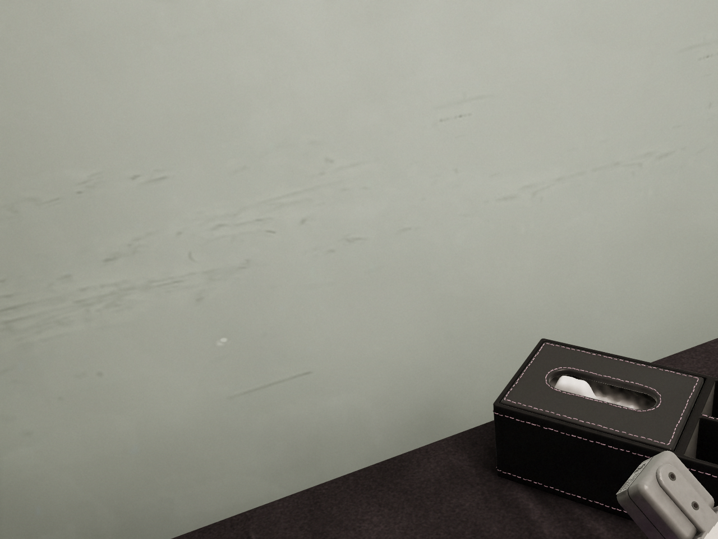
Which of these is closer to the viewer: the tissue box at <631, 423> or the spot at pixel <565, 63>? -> the tissue box at <631, 423>
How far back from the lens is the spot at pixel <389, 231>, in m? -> 1.079 m
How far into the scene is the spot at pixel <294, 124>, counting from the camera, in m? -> 0.973 m
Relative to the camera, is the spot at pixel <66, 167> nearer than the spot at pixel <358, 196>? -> yes
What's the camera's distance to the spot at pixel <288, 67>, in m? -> 0.942 m
